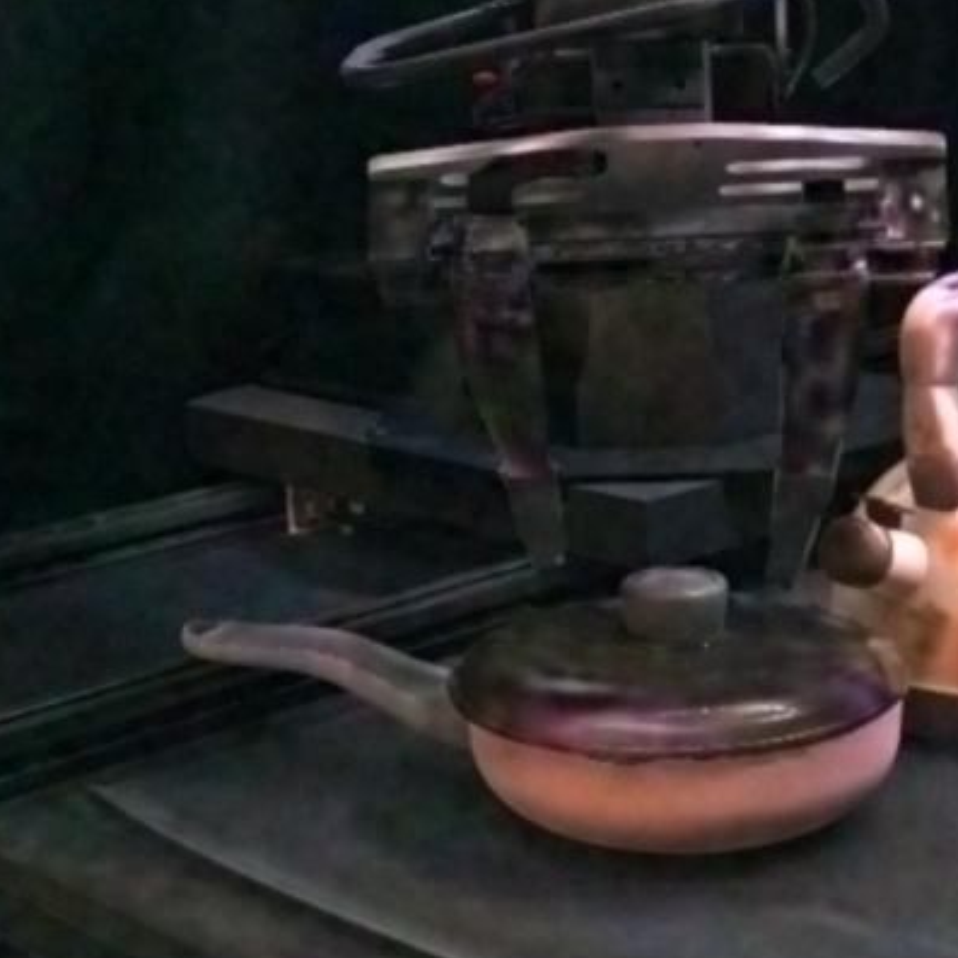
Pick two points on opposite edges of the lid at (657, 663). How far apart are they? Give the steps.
True size ≈ 11.6 cm
Edge pixels: (456, 663), (906, 663)
Size in the image = 906 - 456 = 450 px
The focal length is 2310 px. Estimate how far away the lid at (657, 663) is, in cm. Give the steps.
Distance = focal length · true size / size in the image = 2310 · 11.6 / 450 = 59.5 cm
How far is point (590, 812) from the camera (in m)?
0.562
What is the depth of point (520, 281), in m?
0.589
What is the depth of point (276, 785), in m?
0.641
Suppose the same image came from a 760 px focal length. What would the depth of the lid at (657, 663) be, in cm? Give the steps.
Distance = focal length · true size / size in the image = 760 · 11.6 / 450 = 19.6 cm
